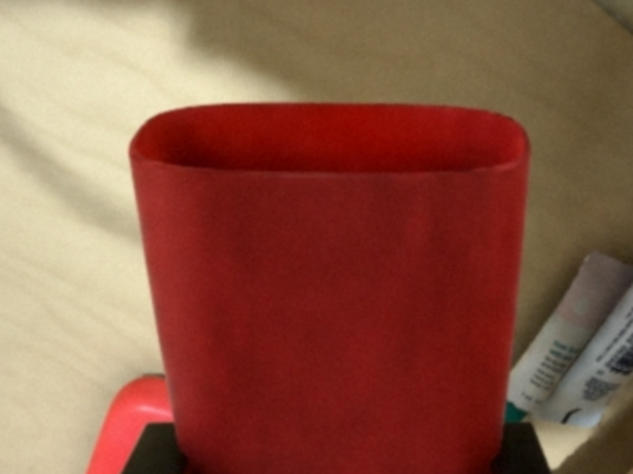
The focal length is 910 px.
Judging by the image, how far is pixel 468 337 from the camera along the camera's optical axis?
0.321 ft

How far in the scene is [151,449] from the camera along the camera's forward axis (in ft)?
0.37

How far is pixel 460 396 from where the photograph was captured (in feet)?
0.33

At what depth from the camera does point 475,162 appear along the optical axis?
0.344ft

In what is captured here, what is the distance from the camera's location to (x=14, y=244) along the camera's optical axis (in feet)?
0.98

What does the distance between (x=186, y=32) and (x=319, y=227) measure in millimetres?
185

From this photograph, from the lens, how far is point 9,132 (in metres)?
0.28

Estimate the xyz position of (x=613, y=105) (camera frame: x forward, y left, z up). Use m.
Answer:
(0.268, -0.089, 0.039)

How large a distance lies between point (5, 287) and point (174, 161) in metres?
0.22

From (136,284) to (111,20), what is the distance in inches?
3.43

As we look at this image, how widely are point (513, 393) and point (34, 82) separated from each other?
181 mm

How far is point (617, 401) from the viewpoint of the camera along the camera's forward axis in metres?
0.32

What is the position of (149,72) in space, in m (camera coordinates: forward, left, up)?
(0.269, 0.048, 0.048)

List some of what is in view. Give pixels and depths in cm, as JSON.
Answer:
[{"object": "red case", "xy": [384, 314], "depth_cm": 9.6}, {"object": "white tube", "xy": [595, 374], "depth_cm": 29.7}]

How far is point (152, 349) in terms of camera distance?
1.035 ft
